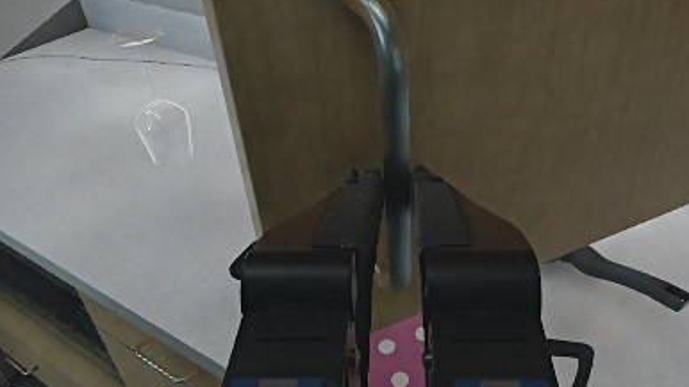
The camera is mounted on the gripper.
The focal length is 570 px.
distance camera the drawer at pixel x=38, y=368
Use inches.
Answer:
58.6 inches from the camera.
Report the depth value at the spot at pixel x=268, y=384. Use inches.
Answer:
Depth: 3.2 inches.
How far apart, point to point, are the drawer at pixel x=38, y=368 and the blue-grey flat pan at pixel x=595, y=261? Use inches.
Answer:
55.0 inches
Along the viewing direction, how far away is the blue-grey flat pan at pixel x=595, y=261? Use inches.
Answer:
Maybe 25.9 inches.
